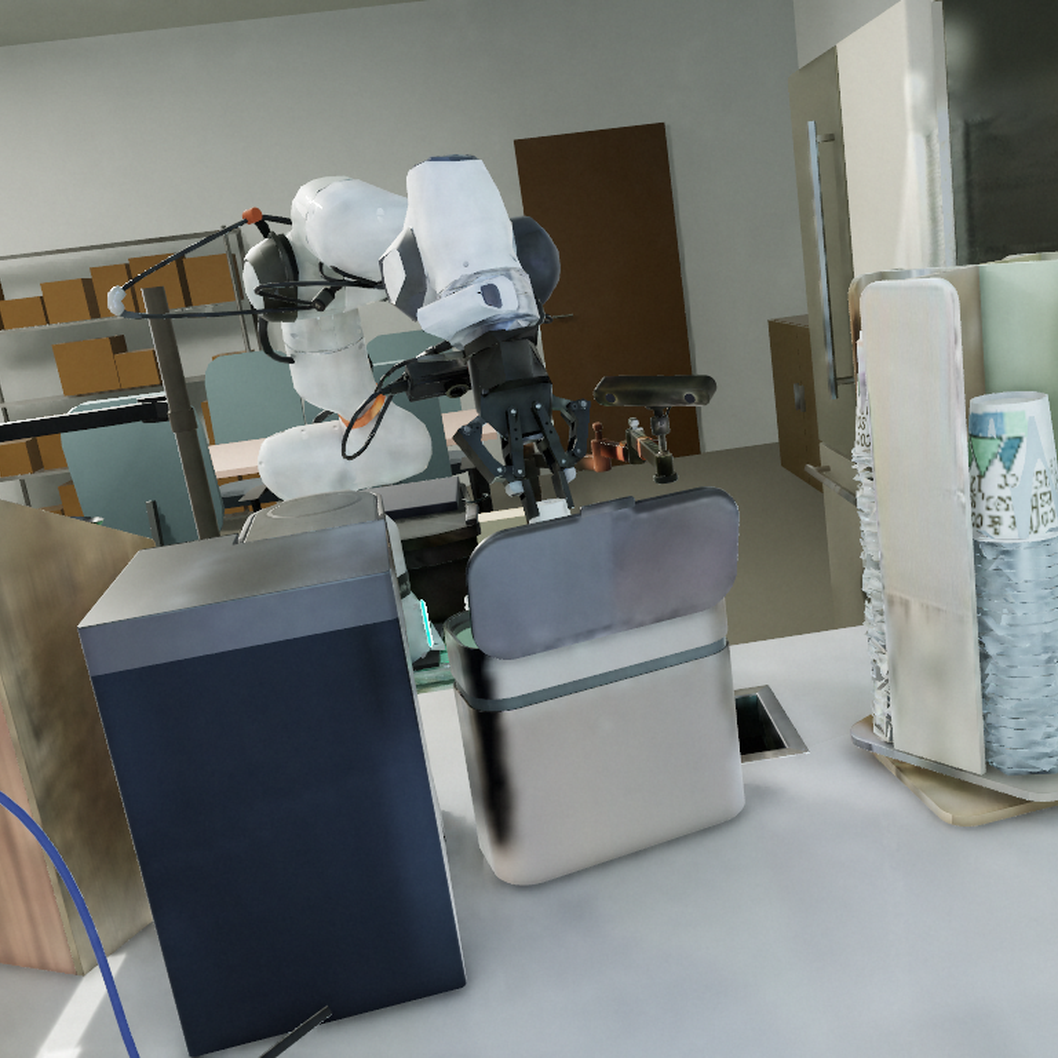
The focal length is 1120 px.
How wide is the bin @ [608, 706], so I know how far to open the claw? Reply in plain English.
About 24.2 centimetres.
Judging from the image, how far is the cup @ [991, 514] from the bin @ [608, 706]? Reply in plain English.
About 35.6 centimetres.
